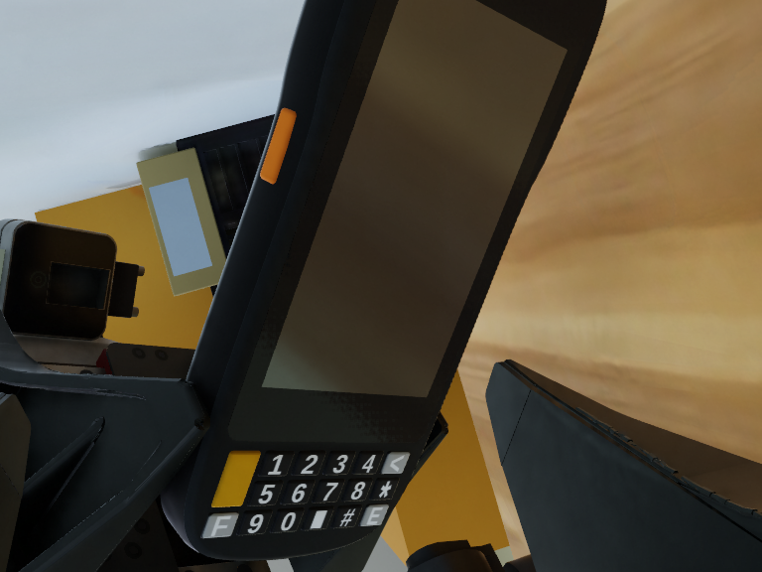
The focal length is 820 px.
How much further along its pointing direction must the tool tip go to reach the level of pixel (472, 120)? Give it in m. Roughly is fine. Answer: 0.06 m.
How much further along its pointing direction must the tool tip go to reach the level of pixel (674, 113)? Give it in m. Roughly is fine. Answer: 0.19 m.
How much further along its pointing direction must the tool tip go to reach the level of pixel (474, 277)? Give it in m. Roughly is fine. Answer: 0.04 m.
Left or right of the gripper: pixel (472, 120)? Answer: Right.
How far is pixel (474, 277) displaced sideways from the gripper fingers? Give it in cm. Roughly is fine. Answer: Right by 5 cm.
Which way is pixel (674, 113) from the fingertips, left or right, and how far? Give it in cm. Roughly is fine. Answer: Right by 18 cm.
